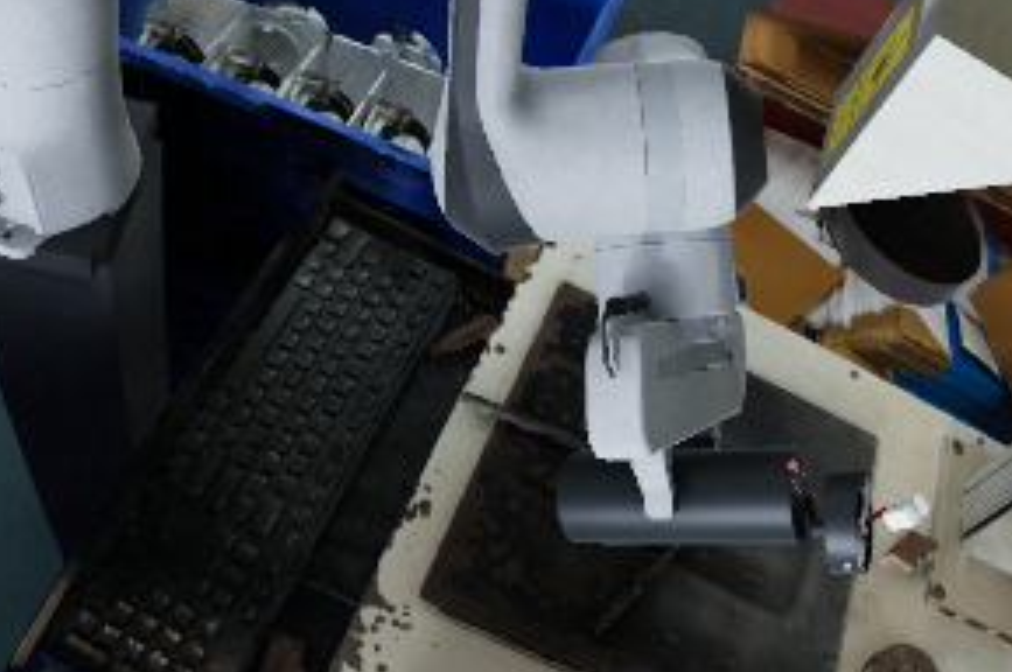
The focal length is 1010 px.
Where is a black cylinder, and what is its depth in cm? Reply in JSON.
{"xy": [758, 488], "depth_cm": 61.1}
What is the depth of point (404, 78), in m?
1.217
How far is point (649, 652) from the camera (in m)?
0.712
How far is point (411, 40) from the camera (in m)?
1.204
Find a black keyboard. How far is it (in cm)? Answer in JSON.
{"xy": [271, 481], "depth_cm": 73.0}
